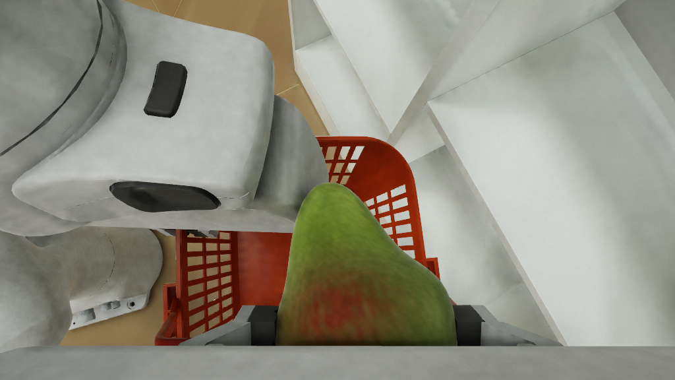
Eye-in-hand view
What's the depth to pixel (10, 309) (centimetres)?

The depth is 33.6 cm.

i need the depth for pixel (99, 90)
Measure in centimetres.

Depth: 11.7 cm.

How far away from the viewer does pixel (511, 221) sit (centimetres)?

Close to 29.9 cm.

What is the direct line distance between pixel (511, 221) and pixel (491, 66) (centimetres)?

The distance is about 12.6 cm.

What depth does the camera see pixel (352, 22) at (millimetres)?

It's 451 mm away.

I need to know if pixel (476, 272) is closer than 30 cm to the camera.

No.

